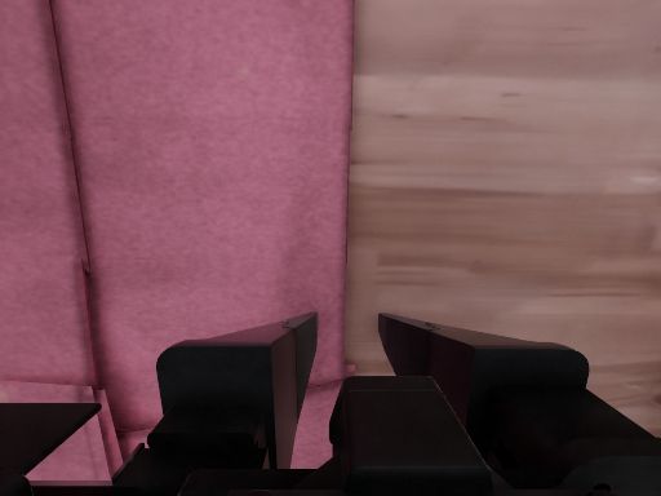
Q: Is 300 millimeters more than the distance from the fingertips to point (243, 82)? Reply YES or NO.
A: YES
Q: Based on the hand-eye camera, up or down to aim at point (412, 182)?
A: up
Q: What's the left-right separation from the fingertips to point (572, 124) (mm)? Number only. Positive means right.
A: 124
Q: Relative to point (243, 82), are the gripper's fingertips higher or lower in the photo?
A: lower
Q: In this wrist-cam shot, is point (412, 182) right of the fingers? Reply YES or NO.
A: YES
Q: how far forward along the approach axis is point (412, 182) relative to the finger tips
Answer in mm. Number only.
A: 14
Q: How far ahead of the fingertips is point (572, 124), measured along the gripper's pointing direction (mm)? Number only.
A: 15
